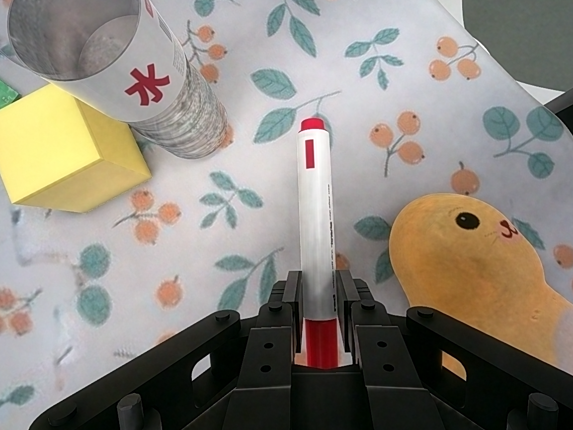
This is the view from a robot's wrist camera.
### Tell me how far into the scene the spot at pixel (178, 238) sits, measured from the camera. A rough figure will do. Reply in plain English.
The distance from the camera to the spot at pixel (178, 238) is 11 inches.

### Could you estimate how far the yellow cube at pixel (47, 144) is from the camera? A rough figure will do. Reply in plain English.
Measured from the camera, the yellow cube at pixel (47, 144) is 9 inches away.

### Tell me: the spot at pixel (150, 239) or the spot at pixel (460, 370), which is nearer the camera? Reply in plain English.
Of the spot at pixel (150, 239) and the spot at pixel (460, 370), the one in front from the camera's view is the spot at pixel (460, 370).

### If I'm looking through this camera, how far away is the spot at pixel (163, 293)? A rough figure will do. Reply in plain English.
From the viewpoint of this photo, the spot at pixel (163, 293) is 11 inches away.

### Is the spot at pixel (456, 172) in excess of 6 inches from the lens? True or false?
True

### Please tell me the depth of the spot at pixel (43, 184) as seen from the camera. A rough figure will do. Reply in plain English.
The spot at pixel (43, 184) is at a depth of 9 inches.

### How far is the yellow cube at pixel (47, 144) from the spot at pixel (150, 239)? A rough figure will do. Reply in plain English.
The straight-line distance between the yellow cube at pixel (47, 144) and the spot at pixel (150, 239) is 4 inches.

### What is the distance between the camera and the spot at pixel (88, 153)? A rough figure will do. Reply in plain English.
The picture puts the spot at pixel (88, 153) at a depth of 9 inches.

